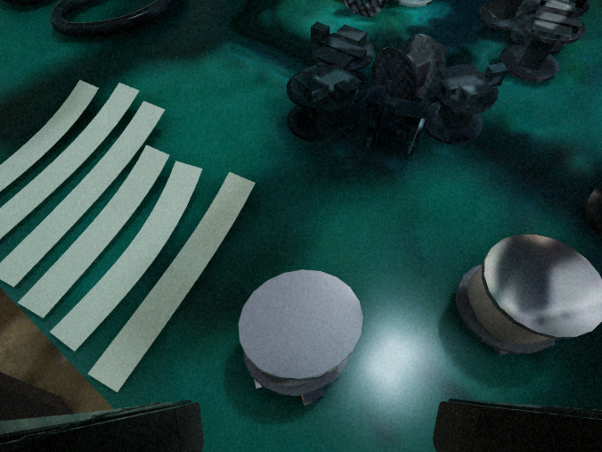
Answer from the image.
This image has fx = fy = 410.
The real-world distance between the grey spool seen at (310,327) and the surface at (35,191) is approximately 13.3 centimetres.
The z-distance from the camera to the white tape strip seen at (136,263) is 15.0 centimetres.
The distance between the lens and the empty black bobbin seen at (382,111) is 16.6 centimetres.
For the surface at (520,30) versus the grey spool seen at (310,327), the deeper object is the surface at (520,30).
Measured from the camera, the surface at (35,191) is 16.8 centimetres away.
As far as I can tell, the surface at (429,111) is 19.9 centimetres from the camera.
The range from the camera to the surface at (510,271) is 12.2 centimetres.
